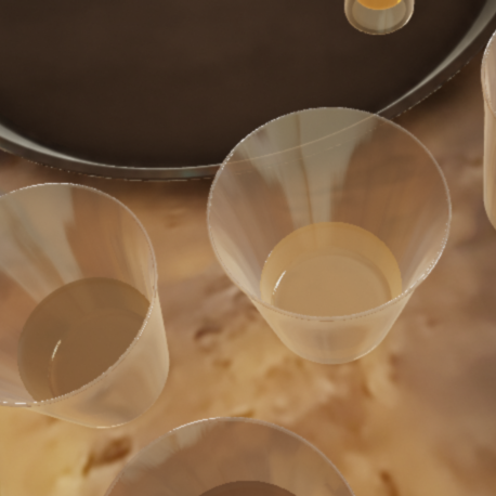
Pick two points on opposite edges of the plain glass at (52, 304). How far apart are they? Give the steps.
True span: about 8.2 cm
Edges: (27, 409), (81, 185)
Span in pixels = sqrt((81 - 27)^2 + (409 - 185)^2) = 230 px
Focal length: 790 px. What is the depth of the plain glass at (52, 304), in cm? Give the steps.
Distance from the camera = focal length * true span / span in pixels = 790 * 8.2 / 230 = 28.2 cm
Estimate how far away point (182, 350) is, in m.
0.33
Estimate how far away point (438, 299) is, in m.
0.32
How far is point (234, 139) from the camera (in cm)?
36.5
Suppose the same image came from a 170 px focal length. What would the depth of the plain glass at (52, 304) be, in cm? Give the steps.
Distance from the camera = focal length * true span / span in pixels = 170 * 8.2 / 230 = 6.1 cm
